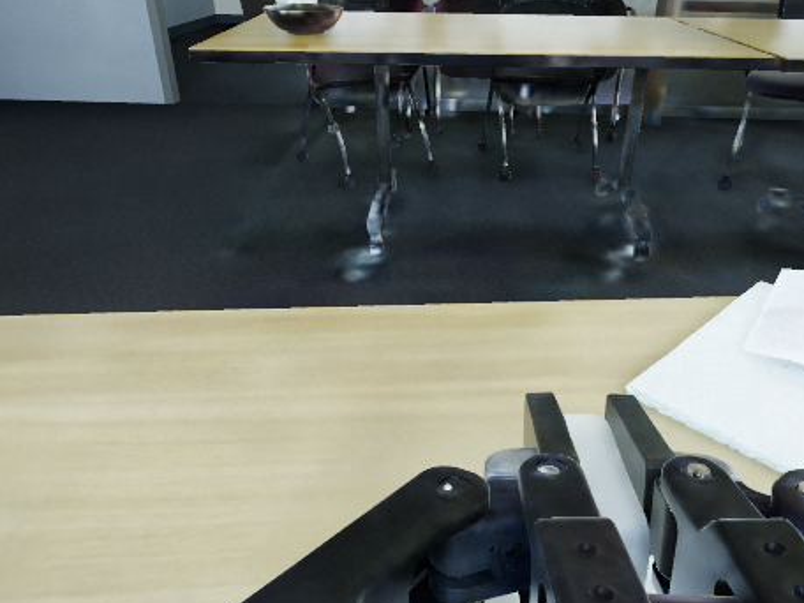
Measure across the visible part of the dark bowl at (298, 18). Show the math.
Real size ~ 17.3 cm
Edge pixels: (269, 19), (339, 19)
Size in pixels = 339 - 269 = 70 px
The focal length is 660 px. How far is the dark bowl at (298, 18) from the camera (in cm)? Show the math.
Depth = focal length * real size / size in pixels = 660 * 17.3 / 70 = 163.1 cm
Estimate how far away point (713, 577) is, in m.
0.099
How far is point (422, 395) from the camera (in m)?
0.392
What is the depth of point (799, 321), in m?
0.428
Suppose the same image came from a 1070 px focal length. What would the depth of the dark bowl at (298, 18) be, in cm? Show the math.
Depth = focal length * real size / size in pixels = 1070 * 17.3 / 70 = 264.4 cm
